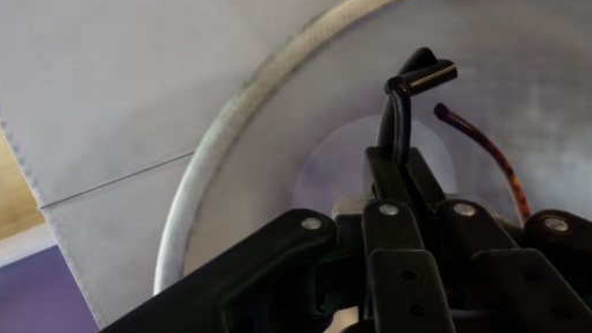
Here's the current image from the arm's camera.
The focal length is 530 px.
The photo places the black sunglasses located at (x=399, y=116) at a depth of 146 millimetres.
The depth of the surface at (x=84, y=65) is 189 millimetres.
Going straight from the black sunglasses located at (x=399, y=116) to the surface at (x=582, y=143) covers 116 millimetres.
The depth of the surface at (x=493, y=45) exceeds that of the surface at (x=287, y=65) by 69 millimetres.
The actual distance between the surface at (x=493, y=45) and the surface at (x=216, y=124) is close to 123 millimetres.
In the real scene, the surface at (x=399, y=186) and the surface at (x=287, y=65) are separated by 42 millimetres, point to point.
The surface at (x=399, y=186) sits 139 millimetres from the camera.
